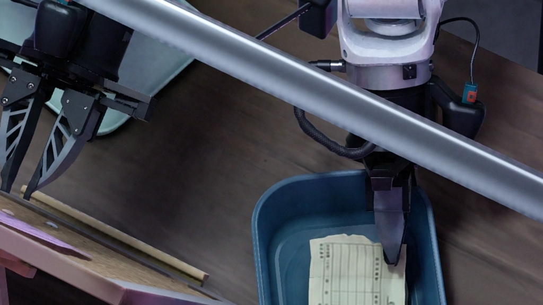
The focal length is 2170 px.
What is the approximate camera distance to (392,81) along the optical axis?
1841 millimetres

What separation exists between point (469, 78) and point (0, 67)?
454mm

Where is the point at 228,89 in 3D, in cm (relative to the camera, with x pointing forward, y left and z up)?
(209.2, 4.2, 6.1)

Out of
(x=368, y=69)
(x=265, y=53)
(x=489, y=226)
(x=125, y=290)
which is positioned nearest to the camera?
(x=265, y=53)

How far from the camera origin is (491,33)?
301.1cm

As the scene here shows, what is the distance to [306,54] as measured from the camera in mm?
2110

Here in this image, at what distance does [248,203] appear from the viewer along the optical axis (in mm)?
2030

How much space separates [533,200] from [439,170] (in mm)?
40

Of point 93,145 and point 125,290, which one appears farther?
point 93,145

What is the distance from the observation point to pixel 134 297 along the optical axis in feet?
5.089

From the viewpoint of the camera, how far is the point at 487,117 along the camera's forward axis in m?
2.072

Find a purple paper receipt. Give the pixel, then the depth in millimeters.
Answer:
(7, 220), 1658 millimeters

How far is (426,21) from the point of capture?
184.6 cm

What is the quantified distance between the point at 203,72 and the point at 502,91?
28.8cm

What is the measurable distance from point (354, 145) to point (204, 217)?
0.209 m

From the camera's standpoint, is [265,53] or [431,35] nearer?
[265,53]

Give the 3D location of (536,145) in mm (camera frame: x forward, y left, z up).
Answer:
(2055, -251, 6)

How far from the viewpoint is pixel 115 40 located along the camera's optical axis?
164.8 cm
